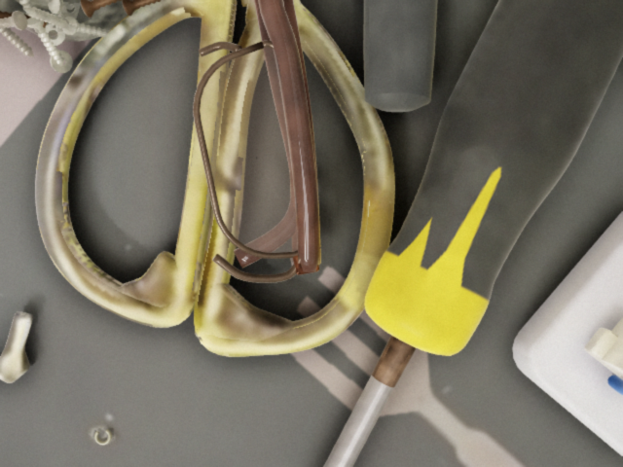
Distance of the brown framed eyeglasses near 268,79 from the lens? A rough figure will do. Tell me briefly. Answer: Approximately 15 cm.
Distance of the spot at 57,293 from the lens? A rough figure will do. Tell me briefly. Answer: Approximately 19 cm.
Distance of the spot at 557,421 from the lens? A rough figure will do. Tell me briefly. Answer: Approximately 18 cm.
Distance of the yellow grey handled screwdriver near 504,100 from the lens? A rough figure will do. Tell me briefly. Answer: Approximately 15 cm.
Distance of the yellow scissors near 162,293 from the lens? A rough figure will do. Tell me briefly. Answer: Approximately 18 cm.
